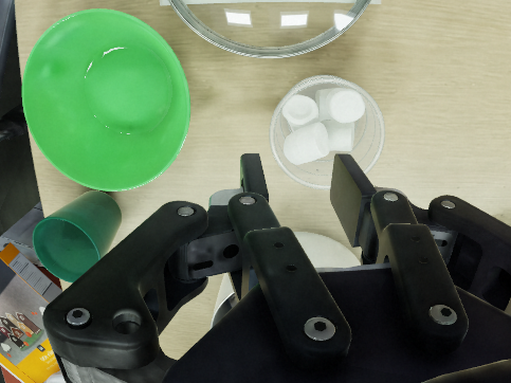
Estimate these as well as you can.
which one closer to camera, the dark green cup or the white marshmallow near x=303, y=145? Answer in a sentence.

It's the white marshmallow.

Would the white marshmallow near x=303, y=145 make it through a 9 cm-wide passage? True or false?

true

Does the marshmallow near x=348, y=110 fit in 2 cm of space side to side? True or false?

false

